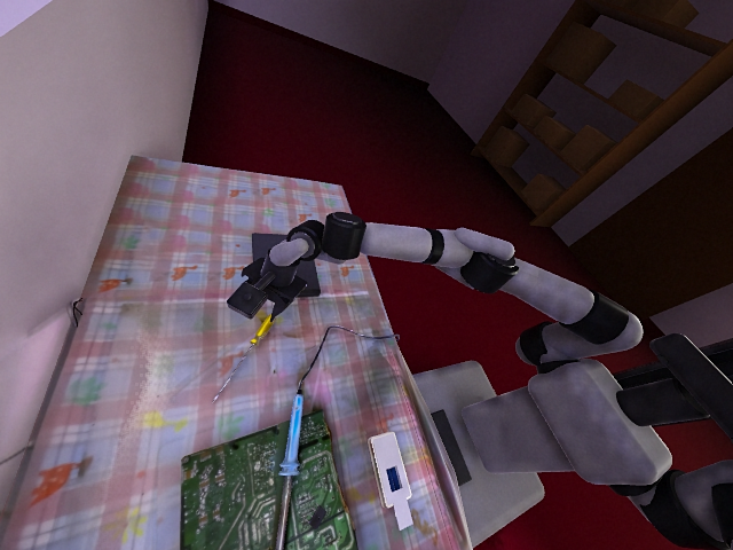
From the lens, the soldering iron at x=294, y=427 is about 43 cm away.
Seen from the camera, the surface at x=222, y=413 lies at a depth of 47 cm.
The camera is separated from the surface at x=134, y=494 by 38 cm.
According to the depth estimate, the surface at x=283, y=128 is 201 cm from the camera.
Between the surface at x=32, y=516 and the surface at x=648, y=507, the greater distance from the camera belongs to the surface at x=648, y=507.
